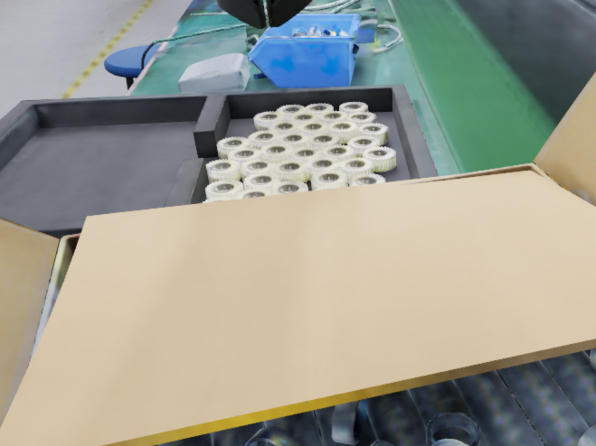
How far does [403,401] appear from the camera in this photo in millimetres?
229

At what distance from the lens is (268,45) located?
84.8cm

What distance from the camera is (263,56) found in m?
0.86

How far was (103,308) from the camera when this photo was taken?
24.5 cm

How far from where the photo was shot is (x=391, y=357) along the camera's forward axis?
187mm

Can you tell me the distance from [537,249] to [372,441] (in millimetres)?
99

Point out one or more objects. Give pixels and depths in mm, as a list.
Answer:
- silver ring [282,437]: 203 mm

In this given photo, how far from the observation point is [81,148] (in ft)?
2.39

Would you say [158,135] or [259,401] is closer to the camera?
[259,401]

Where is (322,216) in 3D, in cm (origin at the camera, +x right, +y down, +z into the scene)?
(1.2, -0.3, 30.7)

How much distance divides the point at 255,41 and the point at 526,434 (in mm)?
924

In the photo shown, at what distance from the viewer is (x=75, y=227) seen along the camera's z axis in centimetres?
52.3

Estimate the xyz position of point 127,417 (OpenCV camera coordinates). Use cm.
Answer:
(-4.4, 5.2, 17.9)

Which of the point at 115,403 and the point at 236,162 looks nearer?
the point at 115,403

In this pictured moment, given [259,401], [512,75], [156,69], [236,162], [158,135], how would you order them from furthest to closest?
[156,69] → [512,75] → [158,135] → [236,162] → [259,401]

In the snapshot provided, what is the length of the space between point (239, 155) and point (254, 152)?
0.051 feet

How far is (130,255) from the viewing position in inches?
11.30

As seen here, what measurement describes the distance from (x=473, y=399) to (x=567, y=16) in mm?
1147
